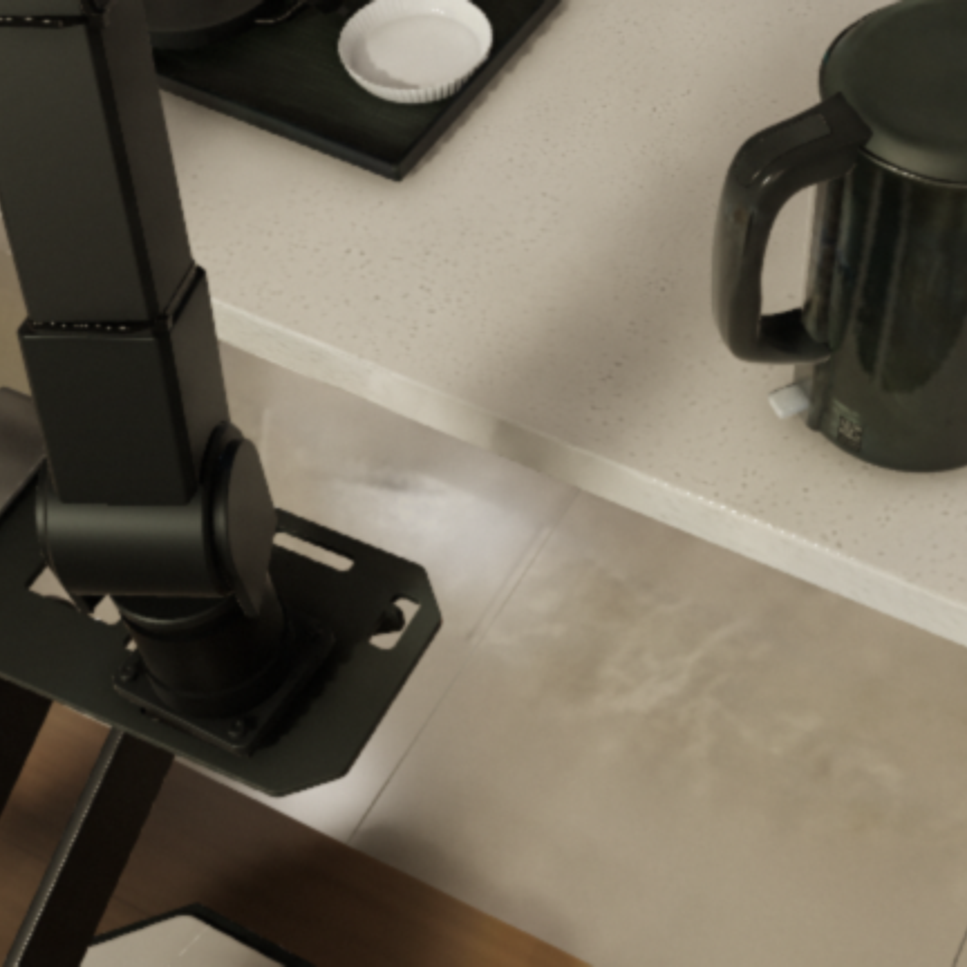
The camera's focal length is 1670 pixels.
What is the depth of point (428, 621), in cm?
84.8
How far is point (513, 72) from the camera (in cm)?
112.7
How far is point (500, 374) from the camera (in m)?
0.97
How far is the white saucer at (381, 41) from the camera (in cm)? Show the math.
Physical span ≈ 10.0 cm
Edges: (338, 51), (489, 51)
Apparent span = 489 − 338 = 151 px
Distance from the camera = focal length × physical span / apparent span = 1670 × 10.0 / 151 = 110.6 cm
